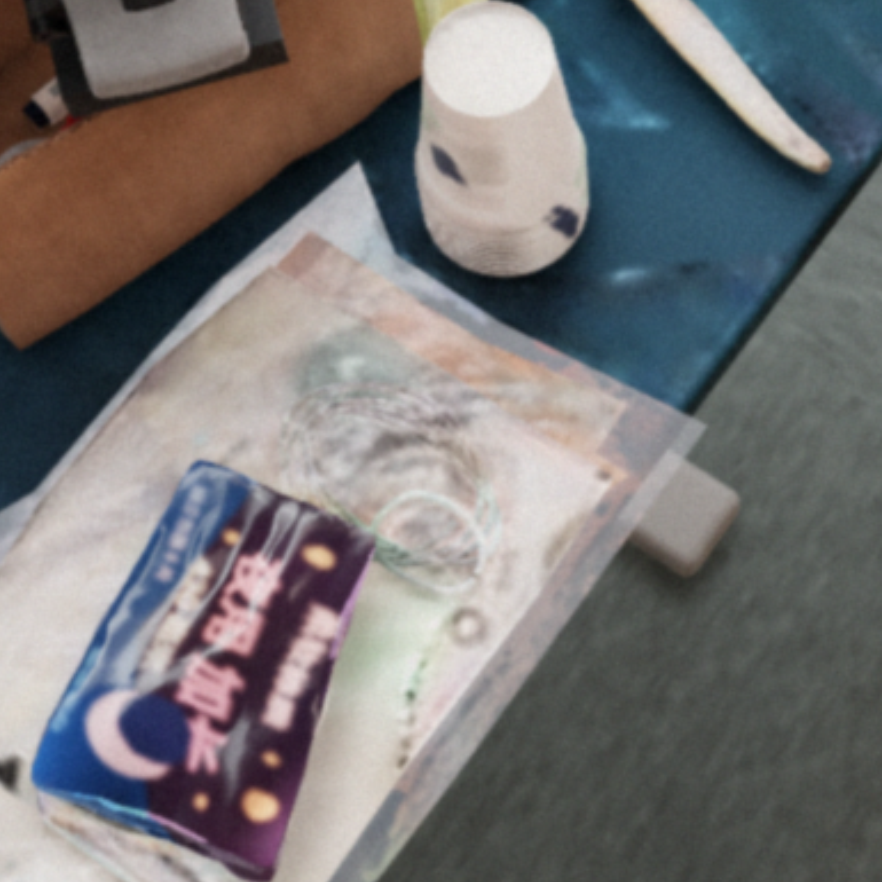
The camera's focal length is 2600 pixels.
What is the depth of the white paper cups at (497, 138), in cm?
114.1
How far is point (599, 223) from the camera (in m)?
1.18
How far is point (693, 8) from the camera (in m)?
1.19
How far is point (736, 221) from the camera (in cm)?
116.8
